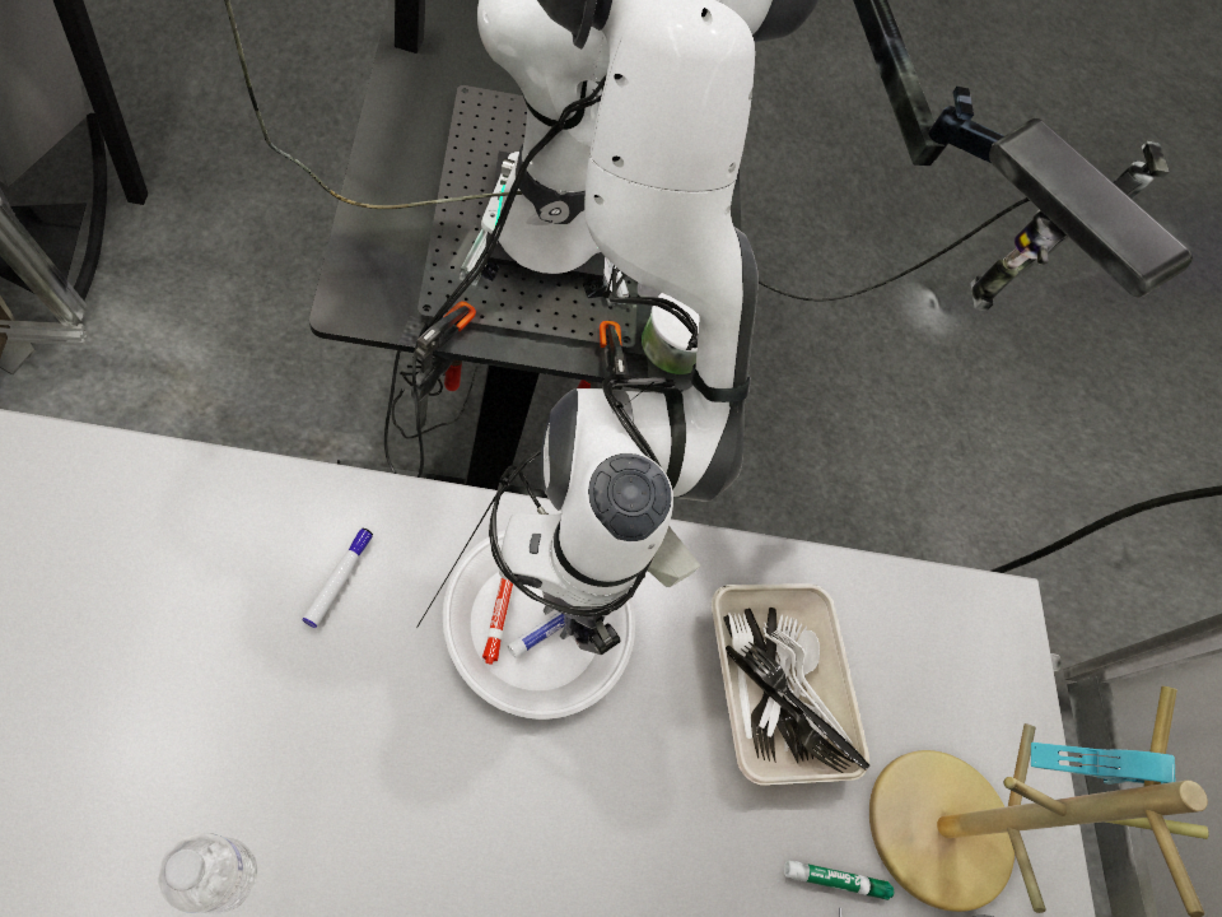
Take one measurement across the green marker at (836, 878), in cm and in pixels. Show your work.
Actual span ≈ 8.9 cm
Endpoints: (784, 867), (869, 886)
Apparent span = √((869 − 784)² + (886 − 867)²) = 87 px
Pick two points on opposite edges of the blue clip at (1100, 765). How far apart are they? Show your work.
Actual span ≈ 11.9 cm
Endpoints: (1031, 760), (1174, 771)
Apparent span = √((1174 − 1031)² + (771 − 760)²) = 143 px
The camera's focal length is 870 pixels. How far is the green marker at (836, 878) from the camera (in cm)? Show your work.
Depth = focal length × actual span / apparent span = 870 × 8.9 / 87 = 89.0 cm
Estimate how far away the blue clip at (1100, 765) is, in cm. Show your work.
Depth = focal length × actual span / apparent span = 870 × 11.9 / 143 = 72.4 cm
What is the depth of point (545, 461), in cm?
79.7
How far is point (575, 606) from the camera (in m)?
0.79
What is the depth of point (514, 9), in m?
0.89
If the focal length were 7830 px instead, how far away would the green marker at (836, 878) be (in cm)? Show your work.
Depth = focal length × actual span / apparent span = 7830 × 8.9 / 87 = 801.0 cm
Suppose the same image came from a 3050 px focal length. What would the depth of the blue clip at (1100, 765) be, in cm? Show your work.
Depth = focal length × actual span / apparent span = 3050 × 11.9 / 143 = 253.8 cm
